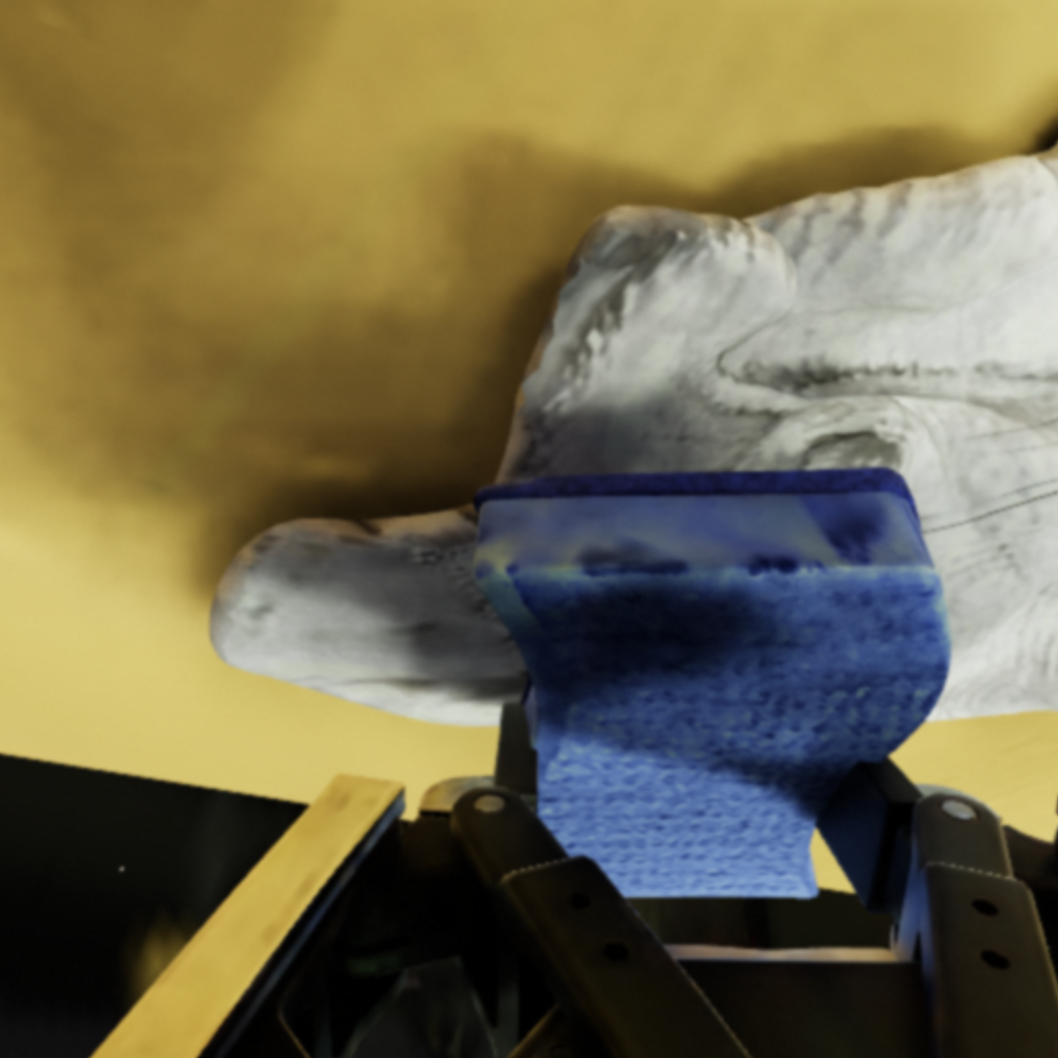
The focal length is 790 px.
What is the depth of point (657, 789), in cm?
15.0
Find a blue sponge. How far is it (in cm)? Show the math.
Position in the image: (727, 595)
Endpoints: (525, 689), (946, 679)
Size in pixels = sqrt((946 - 525)^2 + (689 - 679)^2) = 421 px
Actual size: about 6.5 cm
Depth = focal length * actual size / size in pixels = 790 * 6.5 / 421 = 12.2 cm
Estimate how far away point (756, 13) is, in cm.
10.6
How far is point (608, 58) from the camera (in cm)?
11.1
